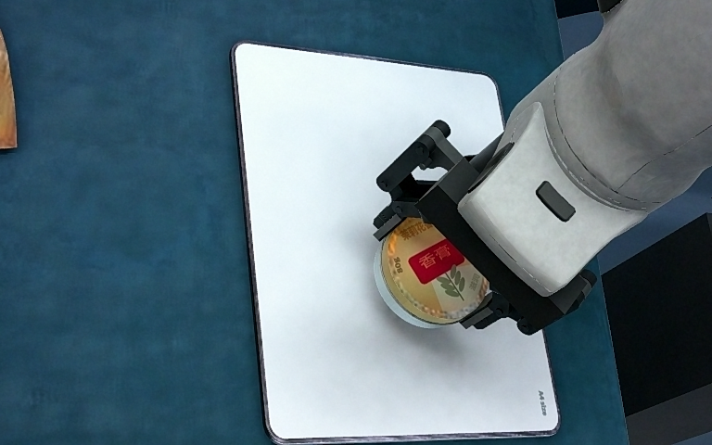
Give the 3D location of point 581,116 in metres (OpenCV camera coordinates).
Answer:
(0.106, -0.050, 0.482)

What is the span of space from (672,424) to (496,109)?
15.22 inches

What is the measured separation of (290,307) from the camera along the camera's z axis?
26.48 inches

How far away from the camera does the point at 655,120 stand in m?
0.45

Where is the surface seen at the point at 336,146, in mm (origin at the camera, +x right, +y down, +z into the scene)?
(-14, -55, 740)

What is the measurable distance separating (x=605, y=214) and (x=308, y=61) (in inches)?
12.85

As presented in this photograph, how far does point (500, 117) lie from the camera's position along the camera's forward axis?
0.82 metres

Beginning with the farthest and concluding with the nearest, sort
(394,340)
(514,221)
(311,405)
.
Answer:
(394,340), (311,405), (514,221)

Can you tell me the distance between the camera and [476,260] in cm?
52.3

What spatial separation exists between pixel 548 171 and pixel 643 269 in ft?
1.60

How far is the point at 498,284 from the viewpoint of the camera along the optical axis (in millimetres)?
525

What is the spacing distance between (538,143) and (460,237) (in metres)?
0.06

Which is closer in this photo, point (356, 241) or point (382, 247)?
point (382, 247)

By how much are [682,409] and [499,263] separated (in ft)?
1.64

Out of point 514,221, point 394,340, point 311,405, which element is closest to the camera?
point 514,221

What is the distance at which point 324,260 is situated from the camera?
0.70 meters

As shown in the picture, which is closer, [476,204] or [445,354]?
[476,204]

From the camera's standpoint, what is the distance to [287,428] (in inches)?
25.11

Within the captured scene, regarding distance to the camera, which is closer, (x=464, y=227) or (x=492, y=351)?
(x=464, y=227)

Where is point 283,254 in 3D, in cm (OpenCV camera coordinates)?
(-4.9, 2.1, 68.6)

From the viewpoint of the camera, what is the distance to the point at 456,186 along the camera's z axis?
511 millimetres

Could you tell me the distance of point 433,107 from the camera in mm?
792

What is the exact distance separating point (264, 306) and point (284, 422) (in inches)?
3.00
